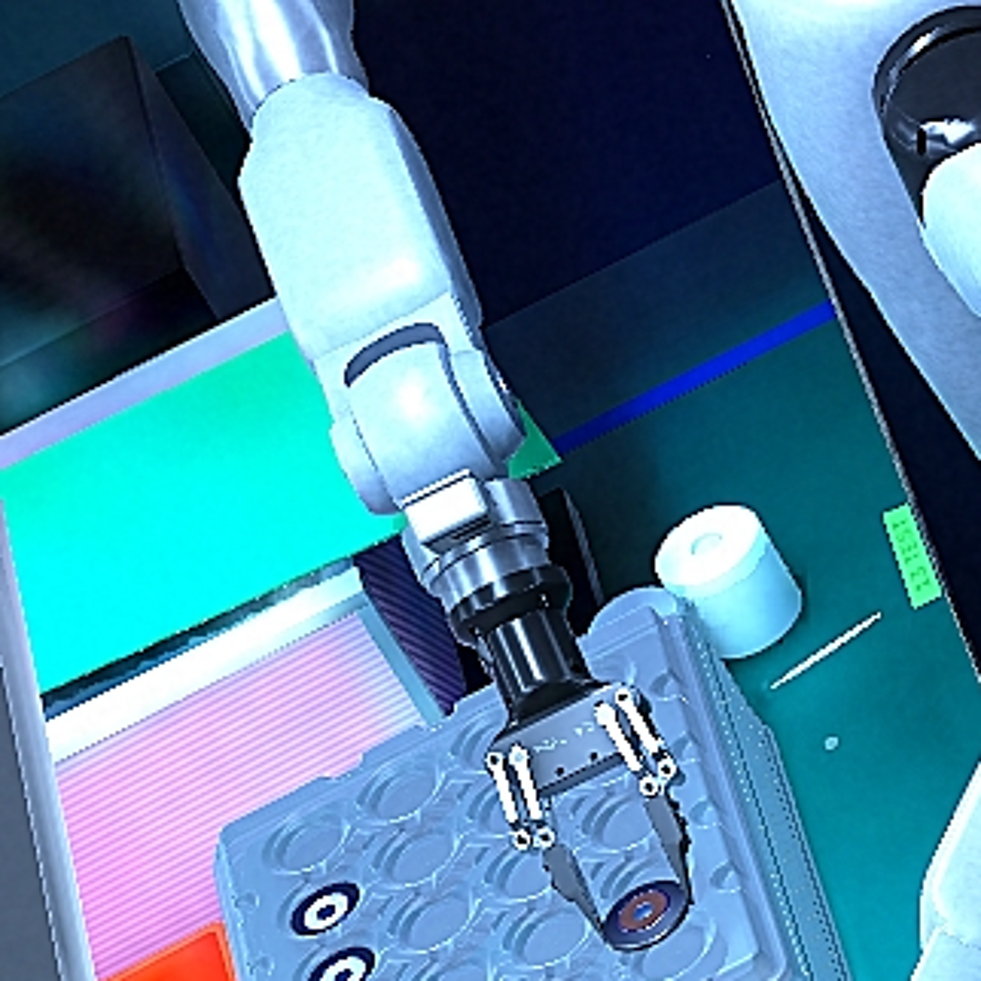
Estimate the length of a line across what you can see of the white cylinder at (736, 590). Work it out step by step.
Real span ≈ 8.9 cm
Edges: (688, 519), (773, 645)
Apparent span = √((773 − 688)² + (645 − 519)²) = 152 px
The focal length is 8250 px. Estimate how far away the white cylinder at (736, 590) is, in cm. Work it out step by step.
Depth = focal length × real span ÷ apparent span = 8250 × 8.9 ÷ 152 = 483.1 cm
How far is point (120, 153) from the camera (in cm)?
500.8
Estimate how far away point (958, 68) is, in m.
4.33
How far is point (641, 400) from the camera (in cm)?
502.4
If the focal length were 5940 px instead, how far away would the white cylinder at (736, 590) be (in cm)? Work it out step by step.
Depth = focal length × real span ÷ apparent span = 5940 × 8.9 ÷ 152 = 347.8 cm
